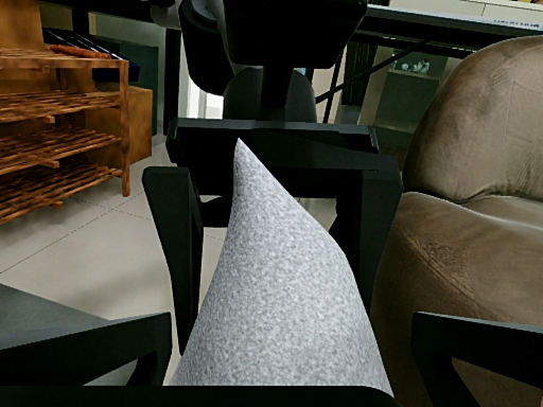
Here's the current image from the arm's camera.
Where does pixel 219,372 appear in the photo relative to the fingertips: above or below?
below
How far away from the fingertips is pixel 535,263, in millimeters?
448 millimeters
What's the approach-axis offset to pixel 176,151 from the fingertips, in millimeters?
56 millimeters
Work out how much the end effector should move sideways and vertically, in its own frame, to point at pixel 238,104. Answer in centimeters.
left: 2.5 centimeters / up: 8.5 centimeters
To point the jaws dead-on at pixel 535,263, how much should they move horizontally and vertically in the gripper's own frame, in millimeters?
right: 322 millimeters / down: 74 millimeters
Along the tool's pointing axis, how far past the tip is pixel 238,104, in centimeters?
8.0 centimeters
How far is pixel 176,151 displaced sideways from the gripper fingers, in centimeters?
left: 5.2 centimeters
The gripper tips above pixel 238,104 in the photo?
no
